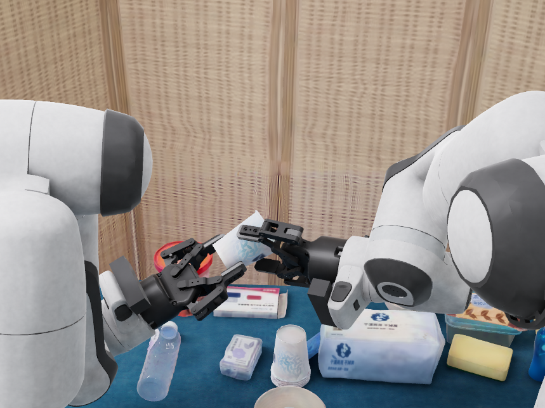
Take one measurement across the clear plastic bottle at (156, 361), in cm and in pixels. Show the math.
Physical span ≈ 5.6 cm
Edge pixels: (145, 358), (175, 367)
Apparent span = √((175 - 145)² + (367 - 358)²) = 31 px
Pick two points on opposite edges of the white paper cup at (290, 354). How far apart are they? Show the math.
Physical span ≈ 10.4 cm
Edge pixels: (290, 324), (290, 382)
Apparent span = 382 - 324 = 58 px
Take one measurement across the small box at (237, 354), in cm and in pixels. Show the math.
Physical span ≈ 6.3 cm
Edge pixels: (225, 349), (256, 363)
Apparent span = √((256 - 225)² + (363 - 349)²) = 34 px
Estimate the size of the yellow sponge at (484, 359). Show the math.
Physical span ≈ 10.9 cm
Edge pixels: (449, 349), (509, 366)
Apparent span = √((509 - 449)² + (366 - 349)²) = 62 px
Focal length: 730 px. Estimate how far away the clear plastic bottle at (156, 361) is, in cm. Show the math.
Distance from the camera = focal length × physical span / apparent span = 730 × 5.6 / 31 = 131.9 cm
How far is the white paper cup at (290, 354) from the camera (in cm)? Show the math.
Distance from the camera = focal length × physical span / apparent span = 730 × 10.4 / 58 = 130.9 cm
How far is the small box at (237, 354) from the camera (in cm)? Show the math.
Distance from the camera = focal length × physical span / apparent span = 730 × 6.3 / 34 = 135.3 cm
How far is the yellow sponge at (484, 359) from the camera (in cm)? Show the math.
Distance from the camera = focal length × physical span / apparent span = 730 × 10.9 / 62 = 128.3 cm
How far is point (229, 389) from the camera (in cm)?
131.6
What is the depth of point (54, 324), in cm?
62.2
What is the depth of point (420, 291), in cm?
89.3
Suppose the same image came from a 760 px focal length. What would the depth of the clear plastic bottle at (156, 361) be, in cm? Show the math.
Distance from the camera = focal length × physical span / apparent span = 760 × 5.6 / 31 = 137.3 cm
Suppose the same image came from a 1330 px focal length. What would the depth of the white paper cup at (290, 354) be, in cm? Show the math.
Distance from the camera = focal length × physical span / apparent span = 1330 × 10.4 / 58 = 238.5 cm
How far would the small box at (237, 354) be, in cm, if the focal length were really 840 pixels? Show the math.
Distance from the camera = focal length × physical span / apparent span = 840 × 6.3 / 34 = 155.6 cm
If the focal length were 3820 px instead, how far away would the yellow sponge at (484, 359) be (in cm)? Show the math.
Distance from the camera = focal length × physical span / apparent span = 3820 × 10.9 / 62 = 671.6 cm
